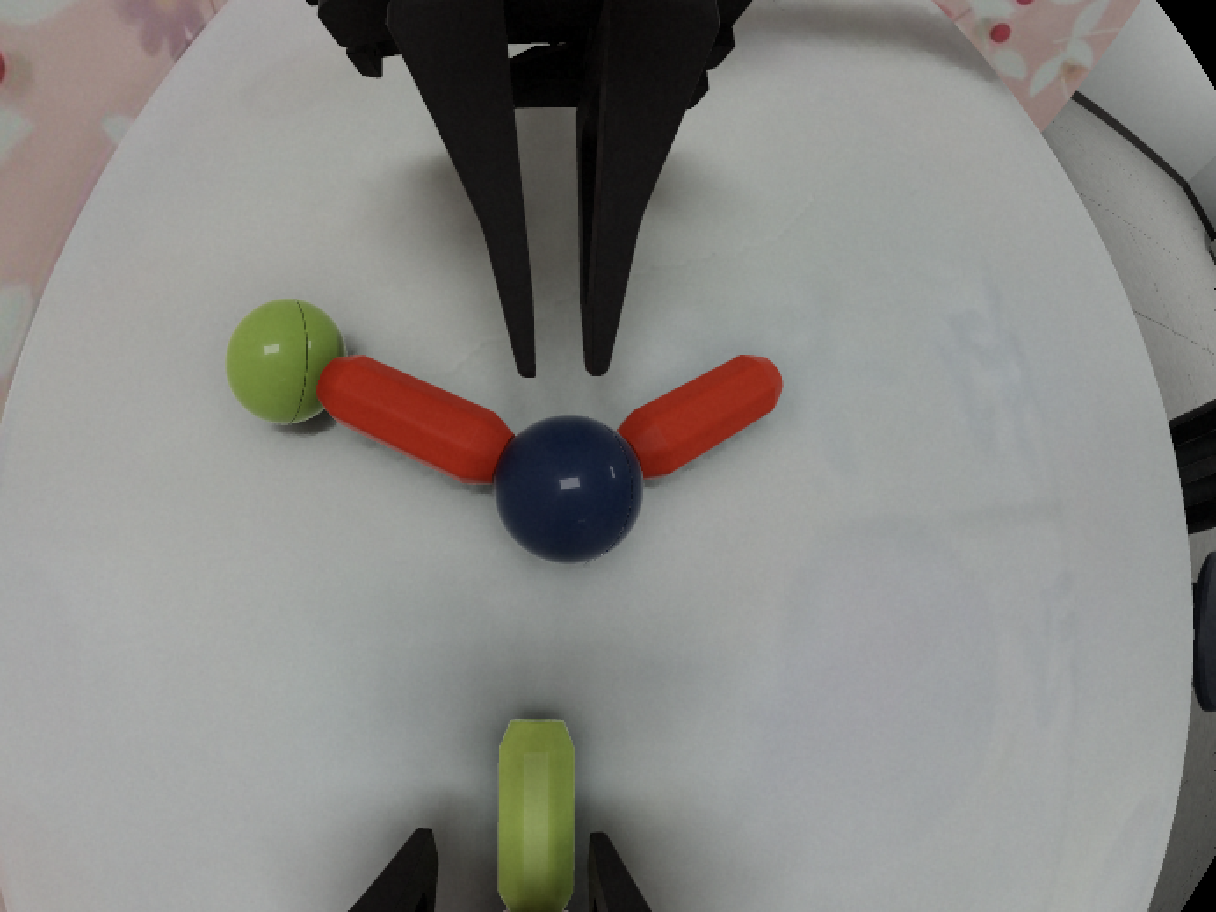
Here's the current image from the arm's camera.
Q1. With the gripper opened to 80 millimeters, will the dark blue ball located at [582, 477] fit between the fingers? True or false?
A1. true

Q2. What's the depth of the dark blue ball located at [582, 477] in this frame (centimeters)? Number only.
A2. 10.7

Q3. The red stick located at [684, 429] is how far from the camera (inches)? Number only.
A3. 4.8

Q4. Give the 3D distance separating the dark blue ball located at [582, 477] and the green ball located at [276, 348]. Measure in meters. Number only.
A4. 0.080

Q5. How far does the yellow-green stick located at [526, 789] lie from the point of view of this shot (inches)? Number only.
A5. 4.1

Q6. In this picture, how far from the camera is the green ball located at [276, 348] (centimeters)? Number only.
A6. 11.7

